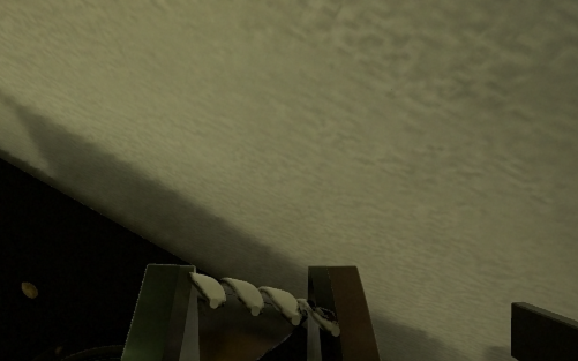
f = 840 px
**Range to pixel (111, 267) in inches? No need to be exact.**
Approximately 15 in.

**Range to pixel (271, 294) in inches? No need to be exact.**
Approximately 4 in.

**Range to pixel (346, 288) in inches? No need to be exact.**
Approximately 5 in.

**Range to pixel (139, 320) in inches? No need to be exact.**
Approximately 4 in.

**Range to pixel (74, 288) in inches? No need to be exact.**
Approximately 15 in.

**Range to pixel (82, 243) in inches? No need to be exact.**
Approximately 15 in.

